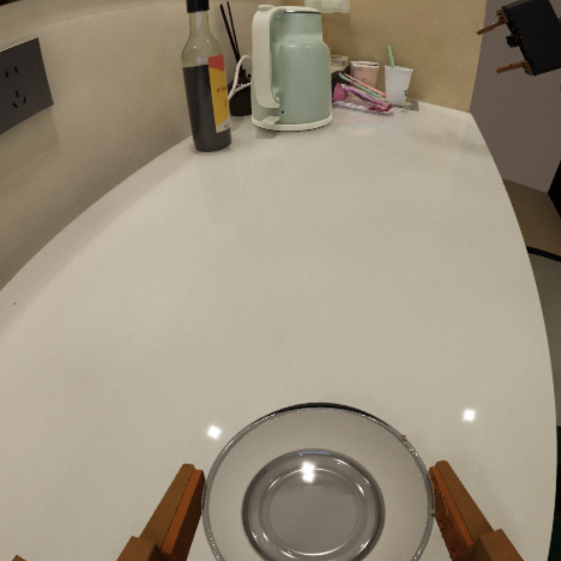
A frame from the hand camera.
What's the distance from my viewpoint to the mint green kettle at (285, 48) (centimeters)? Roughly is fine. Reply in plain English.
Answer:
Looking through the camera, the mint green kettle at (285, 48) is about 41 centimeters away.
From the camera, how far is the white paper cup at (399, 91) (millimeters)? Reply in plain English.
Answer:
The distance between the lens and the white paper cup at (399, 91) is 640 millimeters.
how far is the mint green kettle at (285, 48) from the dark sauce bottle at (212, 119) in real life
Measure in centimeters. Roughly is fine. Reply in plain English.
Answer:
The mint green kettle at (285, 48) lies at a distance from the dark sauce bottle at (212, 119) of about 17 centimeters.
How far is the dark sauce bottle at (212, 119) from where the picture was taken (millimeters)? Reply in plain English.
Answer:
From the lens, the dark sauce bottle at (212, 119) is about 425 millimeters away.
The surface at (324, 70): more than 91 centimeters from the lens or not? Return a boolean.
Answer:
False
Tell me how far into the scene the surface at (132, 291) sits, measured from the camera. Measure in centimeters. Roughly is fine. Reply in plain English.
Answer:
Relative to the camera, the surface at (132, 291) sits at a depth of 26 centimeters.
